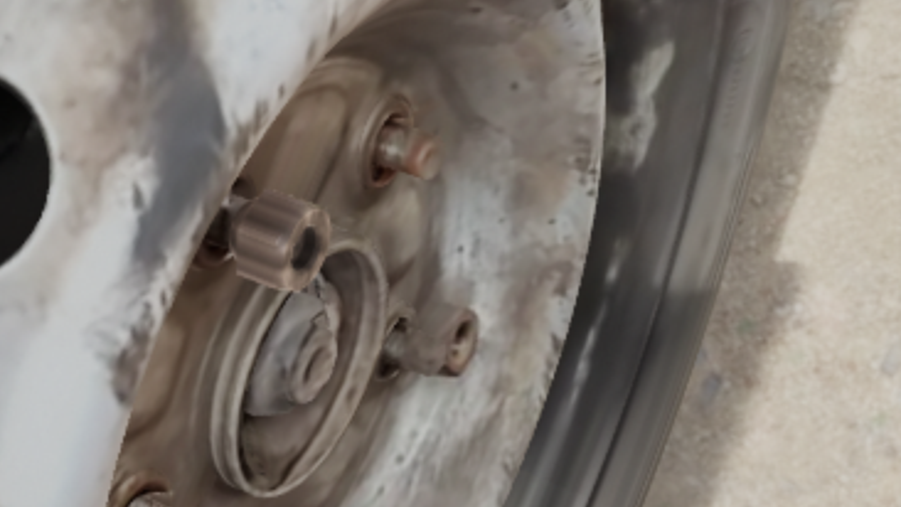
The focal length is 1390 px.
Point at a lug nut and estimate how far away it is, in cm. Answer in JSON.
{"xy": [284, 239], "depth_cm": 28.5}
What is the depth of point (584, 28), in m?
0.373
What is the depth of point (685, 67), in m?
0.501
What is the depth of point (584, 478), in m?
0.544
